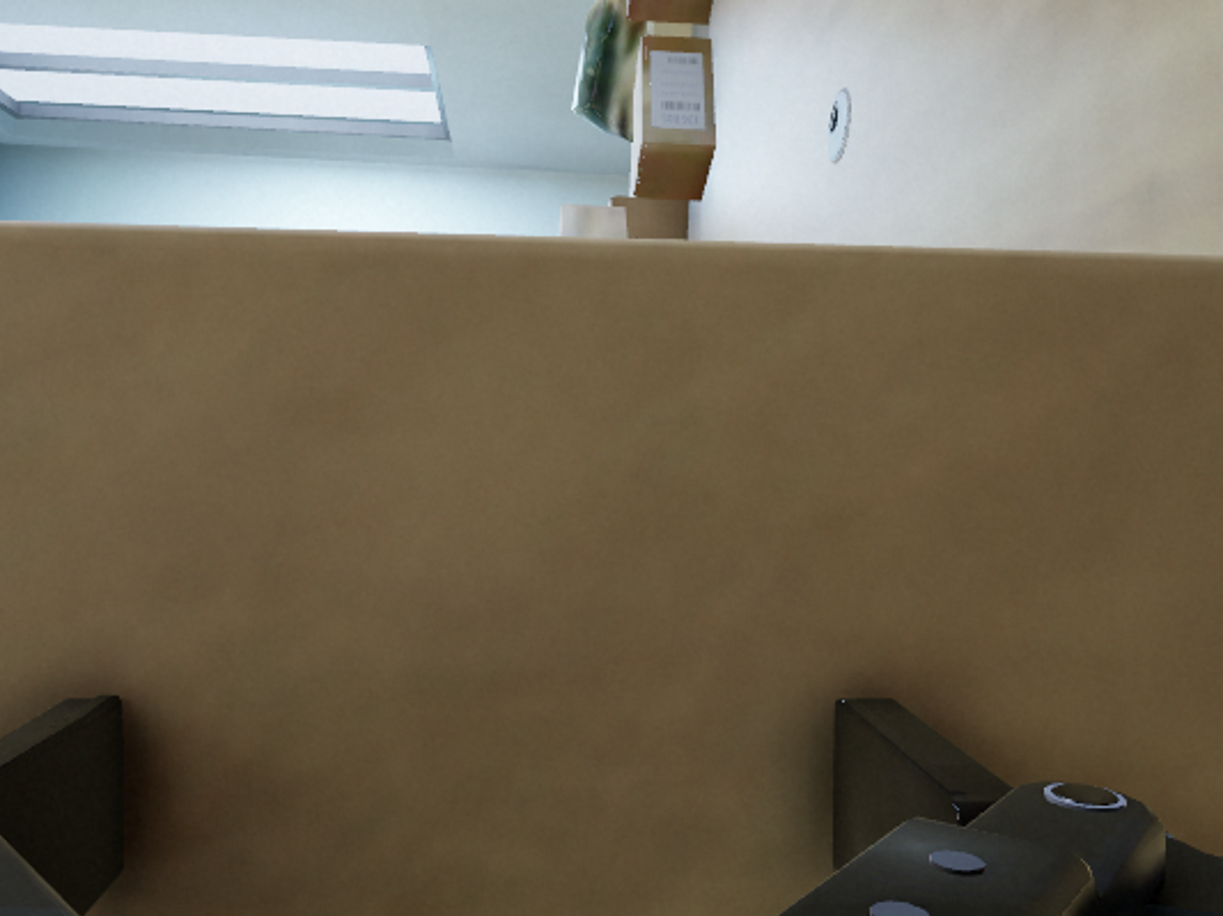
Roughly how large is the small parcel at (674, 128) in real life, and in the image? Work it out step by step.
Physical size ≈ 21.9 cm
Opposite edges: (674, 36), (674, 199)
Size in pixels = 199 − 36 = 163 px
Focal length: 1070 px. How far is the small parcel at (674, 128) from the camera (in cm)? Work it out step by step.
Distance from the camera = focal length × physical size / size in pixels = 1070 × 21.9 / 163 = 143.8 cm
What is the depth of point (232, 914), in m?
0.13
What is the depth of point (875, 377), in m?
0.13
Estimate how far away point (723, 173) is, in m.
1.31
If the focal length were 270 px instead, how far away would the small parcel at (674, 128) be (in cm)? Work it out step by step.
Distance from the camera = focal length × physical size / size in pixels = 270 × 21.9 / 163 = 36.3 cm
